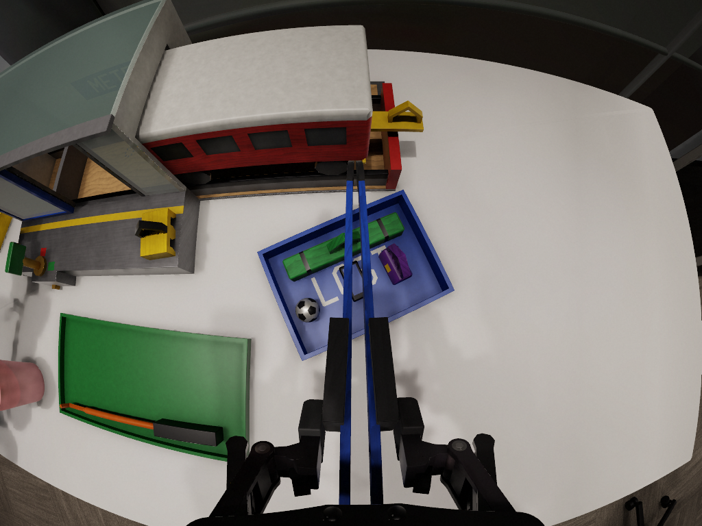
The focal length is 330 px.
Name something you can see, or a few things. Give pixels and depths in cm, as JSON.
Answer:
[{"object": "yellow block", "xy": [151, 227], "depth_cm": 24.9}]

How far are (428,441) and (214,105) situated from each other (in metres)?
0.34

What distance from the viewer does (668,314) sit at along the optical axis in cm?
30.4

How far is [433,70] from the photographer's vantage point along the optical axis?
0.37 metres

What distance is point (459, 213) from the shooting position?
326 millimetres

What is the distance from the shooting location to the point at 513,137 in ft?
1.14

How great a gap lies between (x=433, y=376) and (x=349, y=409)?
0.20 m

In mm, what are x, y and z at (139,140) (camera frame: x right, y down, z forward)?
(-161, -94, 207)

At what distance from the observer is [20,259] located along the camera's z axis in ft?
0.78

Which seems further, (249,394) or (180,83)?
(249,394)

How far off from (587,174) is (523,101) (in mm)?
126

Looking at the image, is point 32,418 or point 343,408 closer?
point 343,408

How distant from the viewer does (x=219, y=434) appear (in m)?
0.27

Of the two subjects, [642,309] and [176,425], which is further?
[642,309]

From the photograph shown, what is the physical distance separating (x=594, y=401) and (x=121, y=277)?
55.0 cm

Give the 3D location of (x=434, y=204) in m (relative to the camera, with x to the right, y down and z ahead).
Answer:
(0.085, -0.060, 0.328)

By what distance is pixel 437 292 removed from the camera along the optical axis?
306mm

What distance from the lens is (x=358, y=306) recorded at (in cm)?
30.3
